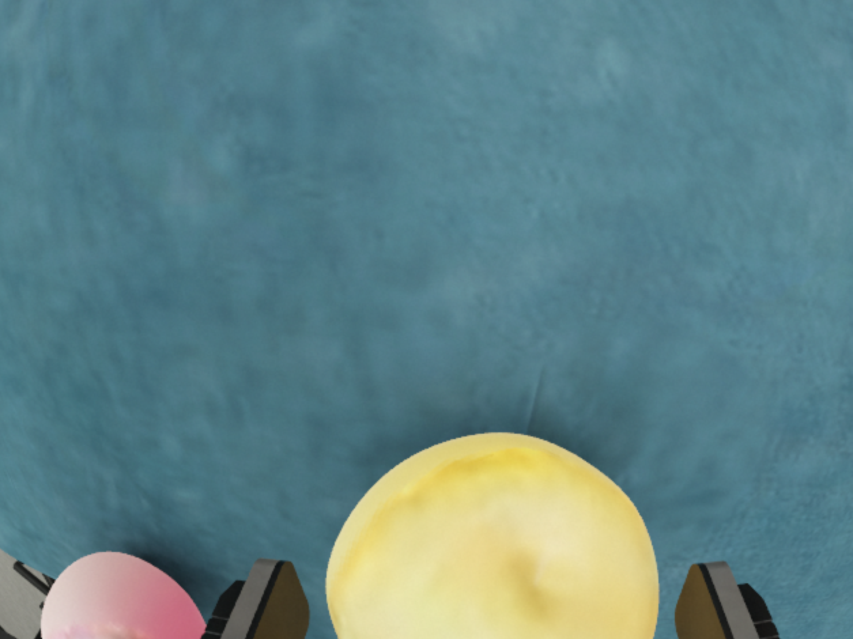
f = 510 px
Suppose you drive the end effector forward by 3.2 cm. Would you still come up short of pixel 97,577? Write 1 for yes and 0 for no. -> 0
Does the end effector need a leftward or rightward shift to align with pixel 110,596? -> Left
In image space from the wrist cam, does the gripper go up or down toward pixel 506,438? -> Up
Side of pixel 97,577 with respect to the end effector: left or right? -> Left
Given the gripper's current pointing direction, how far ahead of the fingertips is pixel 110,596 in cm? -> 1.0 cm
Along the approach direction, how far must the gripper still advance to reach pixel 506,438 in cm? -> 0.9 cm
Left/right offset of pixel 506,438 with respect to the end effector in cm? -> Right by 0.3 cm
